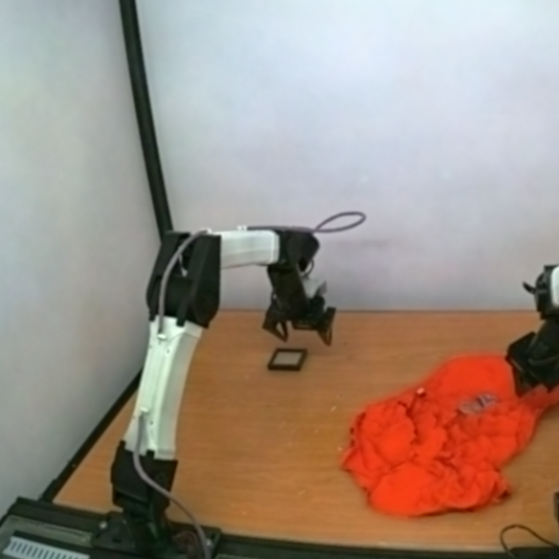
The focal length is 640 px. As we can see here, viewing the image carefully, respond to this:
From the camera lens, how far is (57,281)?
46.46 inches

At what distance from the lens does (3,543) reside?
922 millimetres

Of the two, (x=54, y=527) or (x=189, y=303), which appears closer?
(x=189, y=303)

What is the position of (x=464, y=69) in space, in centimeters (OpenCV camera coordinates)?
(37.1, -43.1, 121.2)

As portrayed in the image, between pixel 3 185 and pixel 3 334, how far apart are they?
0.825 ft

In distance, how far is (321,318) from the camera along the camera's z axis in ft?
3.910

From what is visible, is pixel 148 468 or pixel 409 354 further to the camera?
pixel 409 354

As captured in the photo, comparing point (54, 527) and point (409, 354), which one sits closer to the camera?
point (54, 527)

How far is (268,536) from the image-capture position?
0.893m

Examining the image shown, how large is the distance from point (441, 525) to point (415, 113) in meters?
0.830

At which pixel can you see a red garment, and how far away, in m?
(435,455), 0.963 m

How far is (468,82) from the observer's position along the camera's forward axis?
4.008ft

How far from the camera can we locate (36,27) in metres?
1.073

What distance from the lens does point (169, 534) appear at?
87.2 centimetres

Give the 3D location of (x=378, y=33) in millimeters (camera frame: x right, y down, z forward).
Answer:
(195, -507, 1230)

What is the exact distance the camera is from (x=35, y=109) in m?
1.096

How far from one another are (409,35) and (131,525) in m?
1.035

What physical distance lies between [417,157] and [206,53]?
20.60 inches
